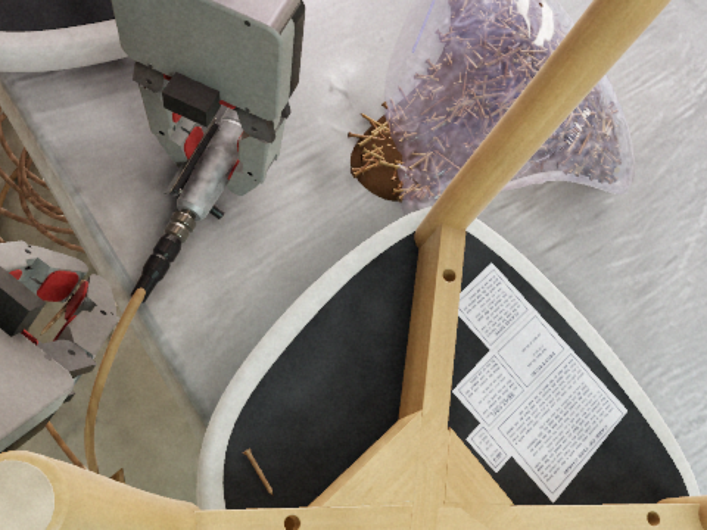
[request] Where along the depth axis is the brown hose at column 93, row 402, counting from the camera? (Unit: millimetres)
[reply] 803 mm.
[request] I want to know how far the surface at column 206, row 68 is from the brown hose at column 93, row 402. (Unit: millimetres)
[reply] 347 mm.
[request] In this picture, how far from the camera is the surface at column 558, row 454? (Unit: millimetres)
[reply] 803 mm.
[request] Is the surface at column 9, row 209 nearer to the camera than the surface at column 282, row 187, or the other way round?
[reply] The surface at column 282, row 187.
